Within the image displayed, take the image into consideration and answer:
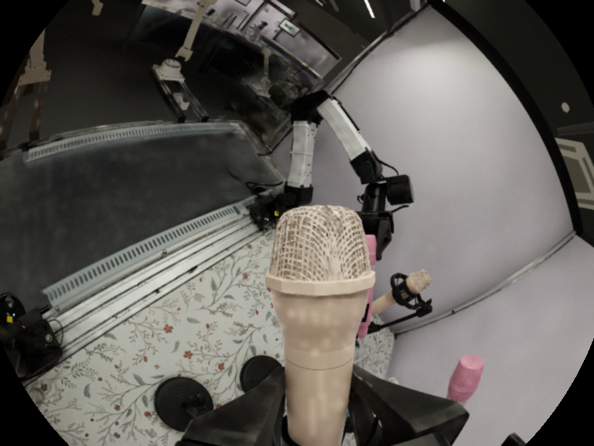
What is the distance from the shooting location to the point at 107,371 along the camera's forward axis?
0.695 feet

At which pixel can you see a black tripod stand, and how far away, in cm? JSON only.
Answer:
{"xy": [424, 306], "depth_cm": 42.4}

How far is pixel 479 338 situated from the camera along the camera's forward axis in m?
0.492

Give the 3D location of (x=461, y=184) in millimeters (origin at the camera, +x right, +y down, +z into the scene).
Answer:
(557, -130, 591)

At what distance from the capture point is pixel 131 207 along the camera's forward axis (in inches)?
16.06

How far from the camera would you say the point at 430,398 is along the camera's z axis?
0.046 metres

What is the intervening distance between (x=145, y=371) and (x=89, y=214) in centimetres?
33.8

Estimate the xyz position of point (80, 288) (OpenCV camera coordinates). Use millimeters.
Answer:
(-397, 120, 250)

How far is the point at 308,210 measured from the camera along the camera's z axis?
0.291 feet

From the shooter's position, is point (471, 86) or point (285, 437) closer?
point (285, 437)

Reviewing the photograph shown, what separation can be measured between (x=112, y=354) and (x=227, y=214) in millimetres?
459

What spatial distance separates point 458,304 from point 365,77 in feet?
3.161

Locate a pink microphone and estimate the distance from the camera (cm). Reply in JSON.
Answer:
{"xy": [465, 385], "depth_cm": 16.0}

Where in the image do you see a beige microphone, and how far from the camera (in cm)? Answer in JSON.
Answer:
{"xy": [389, 298], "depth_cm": 45.6}

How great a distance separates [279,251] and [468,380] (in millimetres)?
293

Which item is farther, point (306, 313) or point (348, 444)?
point (348, 444)

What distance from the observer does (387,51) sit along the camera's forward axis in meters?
0.561

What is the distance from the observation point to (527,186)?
45.2 centimetres

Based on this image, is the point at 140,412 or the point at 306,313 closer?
the point at 306,313

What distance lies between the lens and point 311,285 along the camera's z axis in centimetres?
7.4
